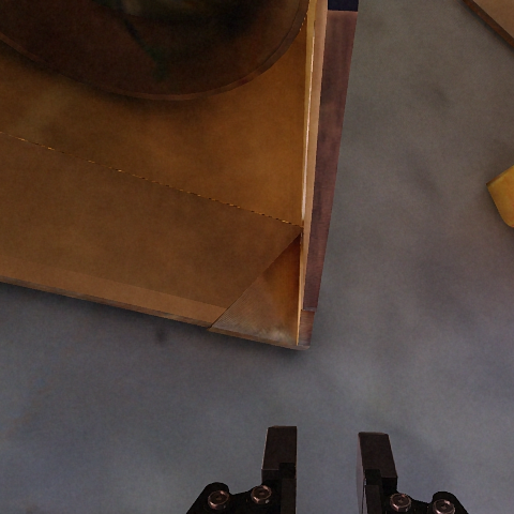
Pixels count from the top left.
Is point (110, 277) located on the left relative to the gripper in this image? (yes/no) Yes
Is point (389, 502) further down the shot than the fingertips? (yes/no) Yes.
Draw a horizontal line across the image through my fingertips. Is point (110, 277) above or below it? Point (110, 277) appears above the fingertips in the image.
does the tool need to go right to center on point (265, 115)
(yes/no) No
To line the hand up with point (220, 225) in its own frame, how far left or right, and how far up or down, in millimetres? You'd move 41 mm left and 33 mm up.
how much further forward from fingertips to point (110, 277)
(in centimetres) Something like 5.6 cm.
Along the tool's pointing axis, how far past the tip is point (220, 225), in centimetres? 9.4 cm ahead.
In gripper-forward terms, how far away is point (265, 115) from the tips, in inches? 5.8 in forward.
